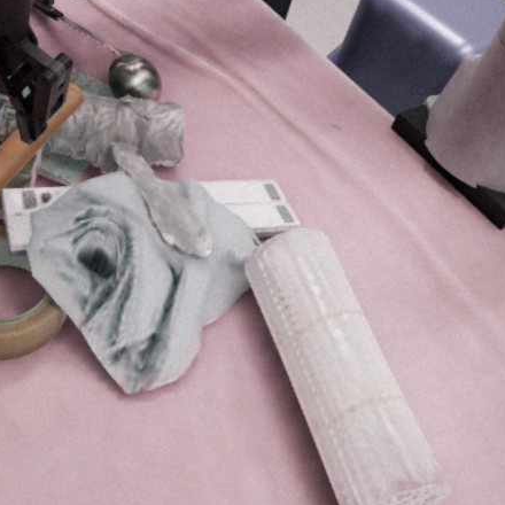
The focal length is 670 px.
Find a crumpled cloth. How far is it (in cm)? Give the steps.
Position in the image: (121, 282)
Edges: (86, 181), (201, 328)
Apparent size = √((201 − 86)² + (328 − 181)²) = 187 px
Physical size ≈ 16.2 cm
Distance = focal length × physical size ÷ apparent size = 670 × 16.2 ÷ 187 = 58.0 cm
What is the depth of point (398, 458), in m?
0.440
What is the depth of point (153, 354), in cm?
52.3
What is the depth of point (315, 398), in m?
0.487
